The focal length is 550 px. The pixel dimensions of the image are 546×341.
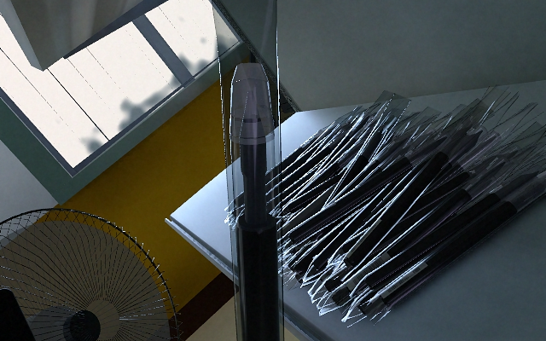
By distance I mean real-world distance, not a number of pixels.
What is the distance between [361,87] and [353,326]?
0.427m

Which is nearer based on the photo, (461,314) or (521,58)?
(461,314)

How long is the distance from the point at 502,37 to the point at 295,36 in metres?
0.341

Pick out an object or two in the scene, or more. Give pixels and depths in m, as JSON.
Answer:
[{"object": "pedestal fan", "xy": [43, 266], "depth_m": 0.952}]

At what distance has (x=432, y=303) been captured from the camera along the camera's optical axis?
11.48 inches

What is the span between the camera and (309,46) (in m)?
0.729

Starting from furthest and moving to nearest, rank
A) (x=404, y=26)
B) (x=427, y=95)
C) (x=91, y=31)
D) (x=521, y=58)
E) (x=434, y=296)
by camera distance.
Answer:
(x=91, y=31) → (x=427, y=95) → (x=404, y=26) → (x=521, y=58) → (x=434, y=296)

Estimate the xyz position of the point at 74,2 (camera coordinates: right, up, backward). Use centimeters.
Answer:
(-19.2, 16.3, -53.3)

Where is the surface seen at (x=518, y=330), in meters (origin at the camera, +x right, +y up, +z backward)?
(0.107, -0.070, -0.240)

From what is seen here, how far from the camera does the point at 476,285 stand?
281mm

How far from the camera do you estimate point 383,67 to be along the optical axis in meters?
0.619

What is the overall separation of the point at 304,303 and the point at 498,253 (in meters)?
0.138

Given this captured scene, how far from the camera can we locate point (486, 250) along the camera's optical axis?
0.300 m

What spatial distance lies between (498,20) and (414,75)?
151 millimetres

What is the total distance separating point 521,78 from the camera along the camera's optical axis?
0.460m

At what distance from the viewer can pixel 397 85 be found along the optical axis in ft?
2.044

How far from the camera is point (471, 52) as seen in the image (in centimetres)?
48.6
